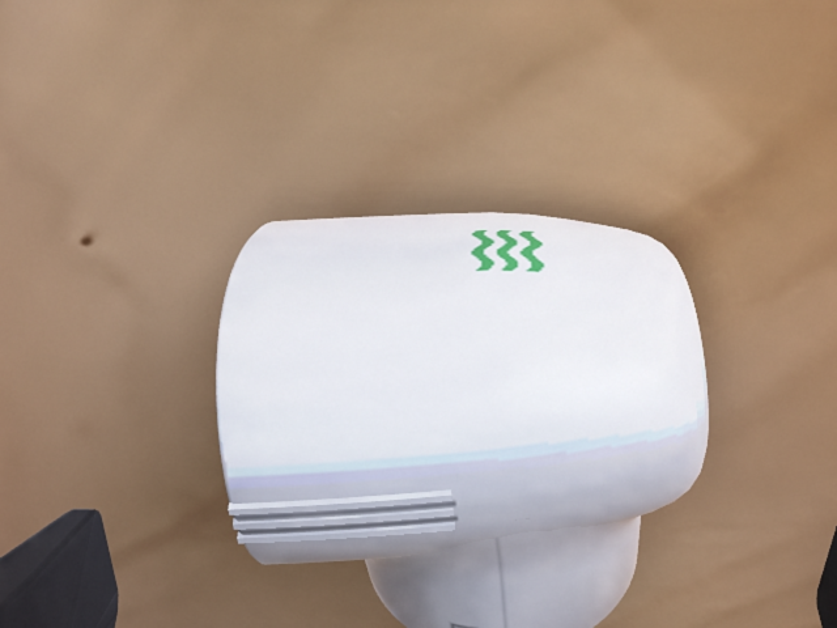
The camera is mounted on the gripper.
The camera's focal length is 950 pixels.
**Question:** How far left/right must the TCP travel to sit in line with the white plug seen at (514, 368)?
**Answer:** Right: 0.5cm.

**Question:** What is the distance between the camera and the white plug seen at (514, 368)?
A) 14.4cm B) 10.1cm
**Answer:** B)

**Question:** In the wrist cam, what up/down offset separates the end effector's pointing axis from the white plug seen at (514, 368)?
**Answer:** Up: 1.8cm.

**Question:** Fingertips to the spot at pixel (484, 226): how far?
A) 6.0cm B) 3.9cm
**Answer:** B)

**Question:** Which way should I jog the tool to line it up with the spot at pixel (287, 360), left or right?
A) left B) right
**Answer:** A)

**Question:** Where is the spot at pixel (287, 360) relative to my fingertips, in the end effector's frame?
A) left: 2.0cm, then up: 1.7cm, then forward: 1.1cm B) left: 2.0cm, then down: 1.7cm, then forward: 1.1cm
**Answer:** A)

